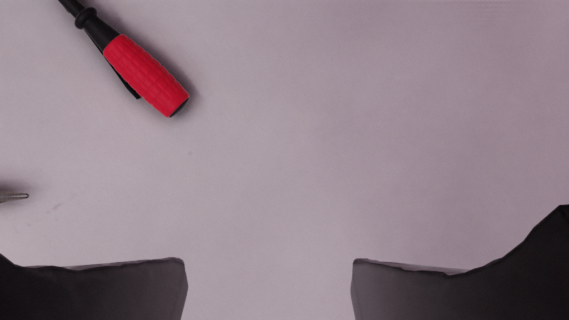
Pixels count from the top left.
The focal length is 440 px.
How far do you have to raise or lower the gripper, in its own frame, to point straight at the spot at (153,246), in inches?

down 4.4 in

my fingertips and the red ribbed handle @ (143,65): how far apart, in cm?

around 19.0 cm

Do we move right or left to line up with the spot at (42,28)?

left

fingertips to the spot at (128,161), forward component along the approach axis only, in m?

around 0.156 m

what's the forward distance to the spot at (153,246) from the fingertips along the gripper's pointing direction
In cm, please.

around 12.8 cm

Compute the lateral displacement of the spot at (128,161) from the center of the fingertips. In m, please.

left 0.097 m

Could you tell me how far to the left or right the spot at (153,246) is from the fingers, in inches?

left 3.2 in

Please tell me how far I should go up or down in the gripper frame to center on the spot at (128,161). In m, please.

down 0.064 m

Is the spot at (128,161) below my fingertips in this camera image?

no

